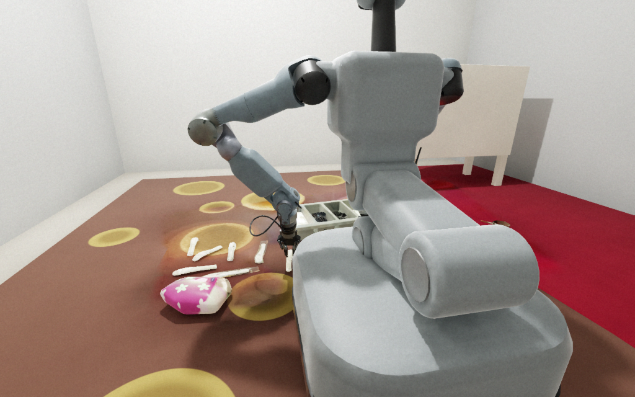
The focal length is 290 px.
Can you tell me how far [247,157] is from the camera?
0.919 metres

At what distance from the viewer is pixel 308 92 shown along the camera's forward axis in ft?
2.564

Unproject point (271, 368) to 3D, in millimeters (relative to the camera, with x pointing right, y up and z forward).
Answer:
(-122, -455, 776)

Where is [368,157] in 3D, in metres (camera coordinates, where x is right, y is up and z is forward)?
(0.148, 0.118, 0.839)

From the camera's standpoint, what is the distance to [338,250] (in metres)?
0.830

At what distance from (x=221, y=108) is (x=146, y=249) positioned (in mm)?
910

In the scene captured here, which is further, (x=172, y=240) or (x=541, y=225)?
(x=541, y=225)

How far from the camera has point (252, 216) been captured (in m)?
1.762

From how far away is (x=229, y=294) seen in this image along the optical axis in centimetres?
103.4

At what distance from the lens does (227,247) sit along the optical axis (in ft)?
4.569

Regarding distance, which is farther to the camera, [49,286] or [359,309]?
[49,286]

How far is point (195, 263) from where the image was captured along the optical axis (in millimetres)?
1262

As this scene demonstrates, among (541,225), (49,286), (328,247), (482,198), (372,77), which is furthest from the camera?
(482,198)

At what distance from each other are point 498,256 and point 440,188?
192.9 centimetres

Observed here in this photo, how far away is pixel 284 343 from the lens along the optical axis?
854 mm

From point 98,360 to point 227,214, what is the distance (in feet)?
3.424

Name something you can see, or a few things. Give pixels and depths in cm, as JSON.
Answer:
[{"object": "large pink tissue pack", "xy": [208, 296], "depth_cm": 95.0}, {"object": "wrapped cutlery pack", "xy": [216, 274], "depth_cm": 115.0}]

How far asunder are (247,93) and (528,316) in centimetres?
86.1
